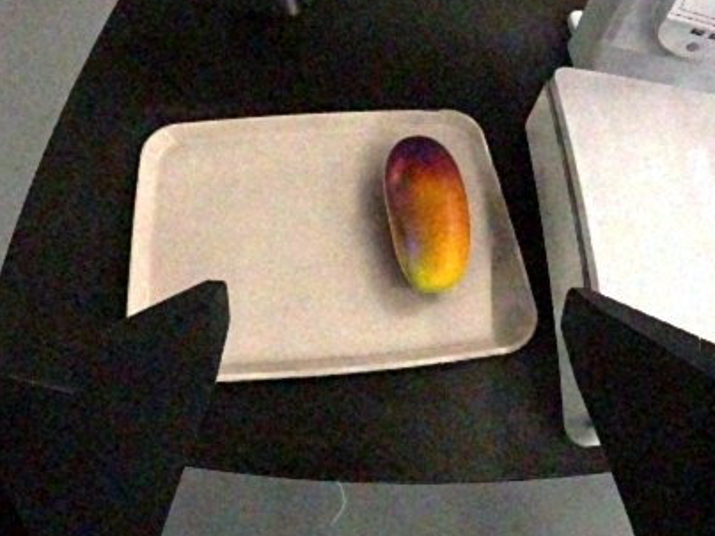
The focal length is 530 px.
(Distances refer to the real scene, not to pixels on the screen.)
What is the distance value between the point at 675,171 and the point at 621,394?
1.187 ft

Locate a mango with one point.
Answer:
(442, 249)

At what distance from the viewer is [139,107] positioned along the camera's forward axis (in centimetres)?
47.0

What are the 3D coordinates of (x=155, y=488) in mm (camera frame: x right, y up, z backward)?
(-33, -37, -77)

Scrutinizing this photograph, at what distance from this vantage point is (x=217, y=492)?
1062mm

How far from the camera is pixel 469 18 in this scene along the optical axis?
555 millimetres

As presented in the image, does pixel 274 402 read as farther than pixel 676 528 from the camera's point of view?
Yes

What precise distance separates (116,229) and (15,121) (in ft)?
4.654

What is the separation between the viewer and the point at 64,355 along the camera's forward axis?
67 mm

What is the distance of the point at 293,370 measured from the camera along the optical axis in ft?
1.207

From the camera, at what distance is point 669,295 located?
0.320 m

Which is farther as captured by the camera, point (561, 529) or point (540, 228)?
point (561, 529)

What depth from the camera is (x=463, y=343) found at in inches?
15.51

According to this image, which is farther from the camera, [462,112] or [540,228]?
[462,112]

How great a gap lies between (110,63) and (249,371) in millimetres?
367

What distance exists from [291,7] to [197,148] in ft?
0.629

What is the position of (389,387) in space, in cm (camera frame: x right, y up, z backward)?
(2.3, -8.8, -38.0)

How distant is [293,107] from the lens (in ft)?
1.576
